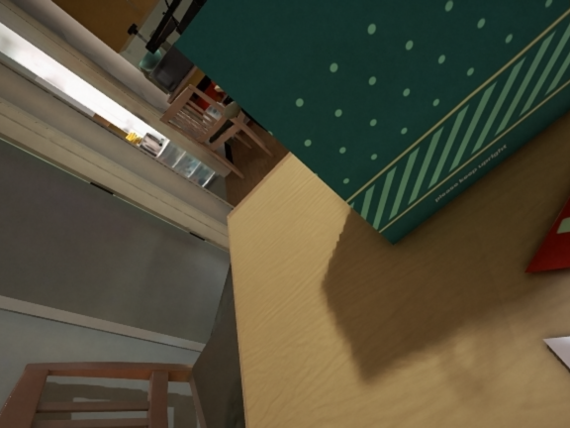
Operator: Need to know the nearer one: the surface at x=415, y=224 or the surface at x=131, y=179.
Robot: The surface at x=415, y=224
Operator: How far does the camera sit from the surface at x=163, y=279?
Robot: About 167.6 cm
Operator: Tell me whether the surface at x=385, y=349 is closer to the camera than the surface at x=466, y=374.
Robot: Nope
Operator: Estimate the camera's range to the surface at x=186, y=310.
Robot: About 171.3 cm
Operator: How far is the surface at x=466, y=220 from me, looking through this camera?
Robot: About 25.3 cm
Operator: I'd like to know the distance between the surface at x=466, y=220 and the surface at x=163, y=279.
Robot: About 172.7 cm
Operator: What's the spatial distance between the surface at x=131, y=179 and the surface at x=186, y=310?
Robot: About 84.9 cm
